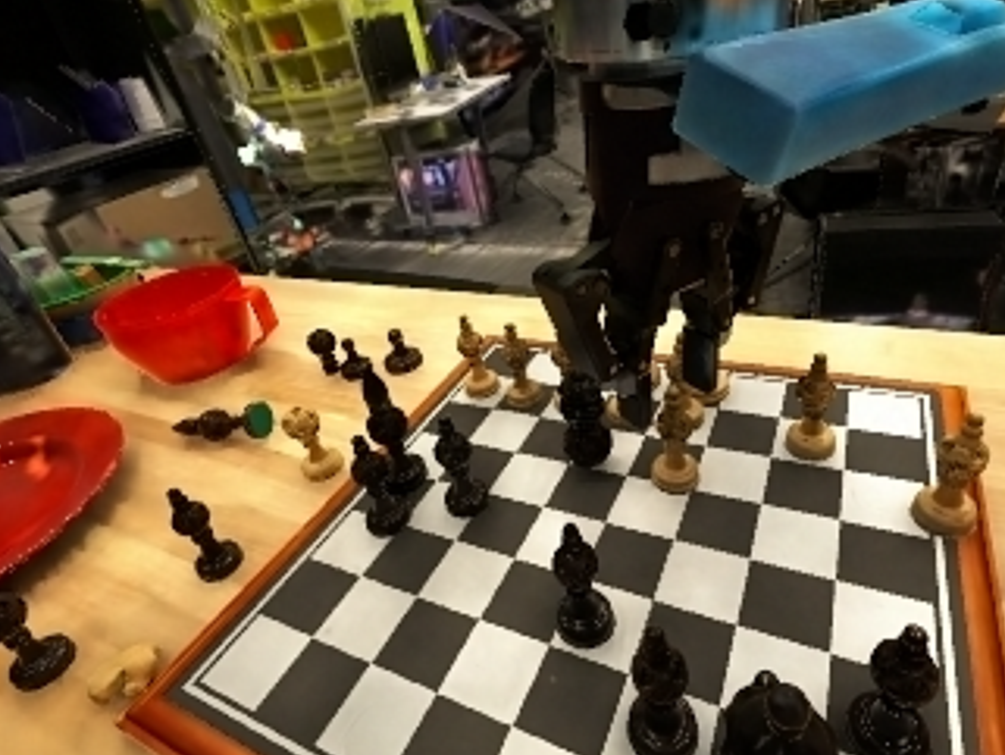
Looking at the red cup located at [170, 336], how wide is it? Answer: about 14.3 centimetres
How far from the camera would you say the red cup located at [170, 336] is? Answer: about 55.6 centimetres
